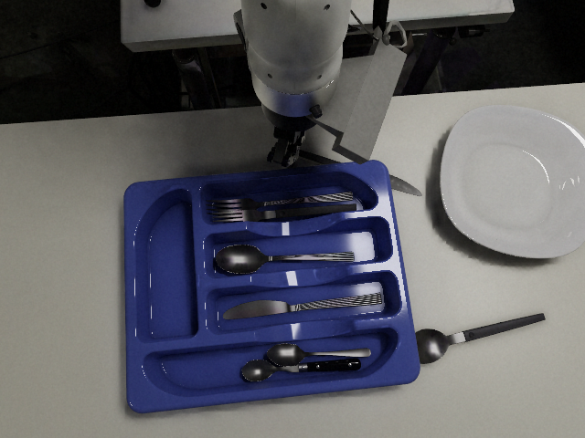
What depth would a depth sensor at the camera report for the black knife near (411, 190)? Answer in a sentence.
In this image, the depth of the black knife near (411, 190) is roughly 0.644 metres.
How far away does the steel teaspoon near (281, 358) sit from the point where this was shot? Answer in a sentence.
Seen from the camera, the steel teaspoon near (281, 358) lies at a depth of 0.579 metres.
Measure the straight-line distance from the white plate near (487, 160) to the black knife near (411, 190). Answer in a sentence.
In the real scene, the white plate near (487, 160) and the black knife near (411, 190) are separated by 0.119 metres, point to point.
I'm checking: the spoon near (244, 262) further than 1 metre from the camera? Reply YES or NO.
NO
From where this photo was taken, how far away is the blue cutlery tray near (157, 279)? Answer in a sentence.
In this image, the depth of the blue cutlery tray near (157, 279) is roughly 0.609 metres.
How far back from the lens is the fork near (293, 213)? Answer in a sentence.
The camera sees the fork near (293, 213) at a depth of 0.620 metres.
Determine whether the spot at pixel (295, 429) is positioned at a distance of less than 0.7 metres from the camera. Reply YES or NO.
YES
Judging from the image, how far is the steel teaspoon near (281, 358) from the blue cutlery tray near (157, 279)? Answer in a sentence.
Measured in 3D, the distance from the steel teaspoon near (281, 358) to the blue cutlery tray near (157, 279) is 0.194 metres.
